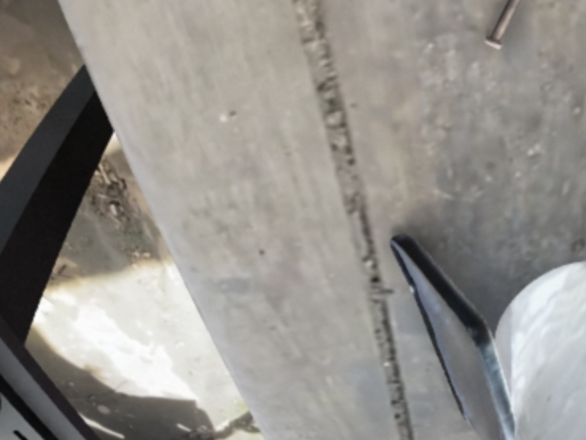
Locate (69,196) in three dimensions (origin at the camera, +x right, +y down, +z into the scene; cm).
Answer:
(-18.6, -2.3, 47.4)

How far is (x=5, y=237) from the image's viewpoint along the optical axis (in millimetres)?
375

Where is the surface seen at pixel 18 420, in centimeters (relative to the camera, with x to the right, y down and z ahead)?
(-17.4, 12.0, 33.3)

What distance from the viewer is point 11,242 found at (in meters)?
0.375

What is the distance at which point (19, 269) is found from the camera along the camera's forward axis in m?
0.377

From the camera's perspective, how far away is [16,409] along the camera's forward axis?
0.327m

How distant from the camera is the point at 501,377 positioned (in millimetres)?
228

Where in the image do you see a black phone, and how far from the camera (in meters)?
[440, 296], 0.233 meters

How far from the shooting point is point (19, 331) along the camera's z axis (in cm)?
35.9

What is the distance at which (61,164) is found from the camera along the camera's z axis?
471 millimetres

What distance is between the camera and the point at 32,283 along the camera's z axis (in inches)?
15.31
